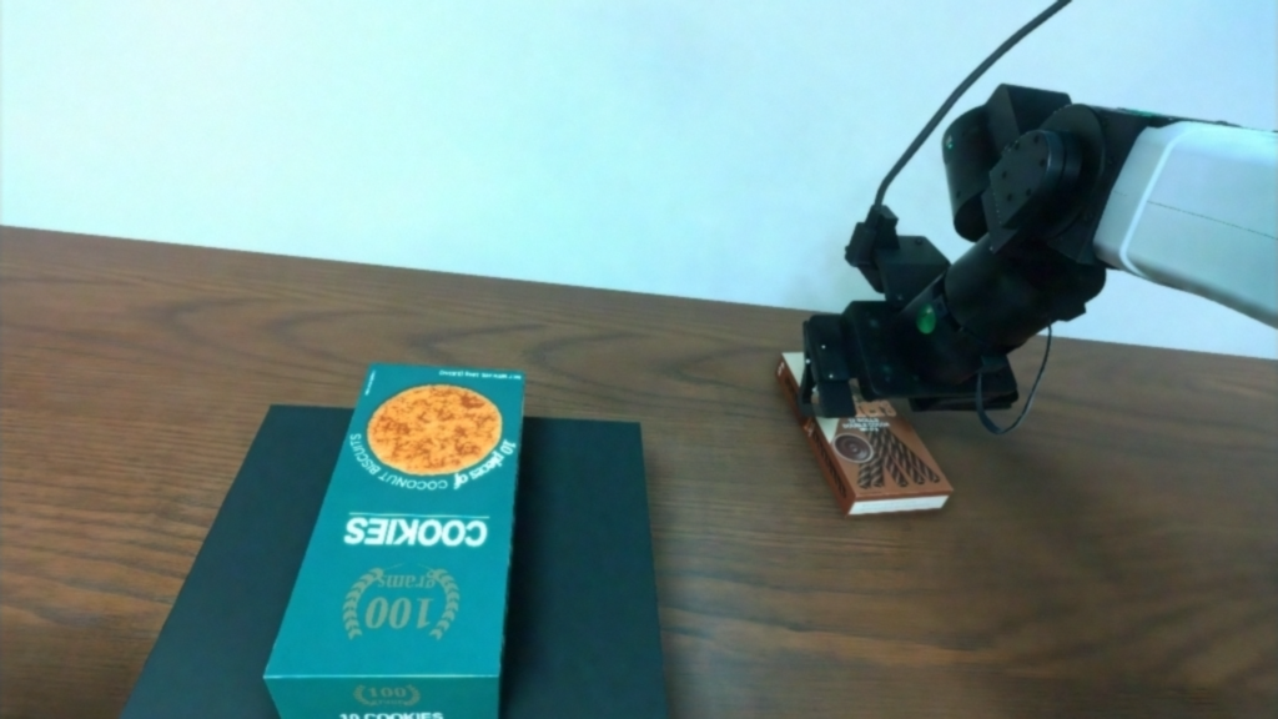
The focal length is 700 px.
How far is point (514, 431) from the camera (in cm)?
32.3
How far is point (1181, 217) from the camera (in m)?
0.237
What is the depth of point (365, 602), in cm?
25.0
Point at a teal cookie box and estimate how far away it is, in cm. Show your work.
Pixel: (439, 586)
Edge pixels: (310, 537), (512, 553)
Size in pixels = √((512 − 310)² + (553 − 537)²) = 203 px
Physical size ≈ 7.7 cm
Depth = focal length × physical size ÷ size in pixels = 700 × 7.7 ÷ 203 = 26.6 cm
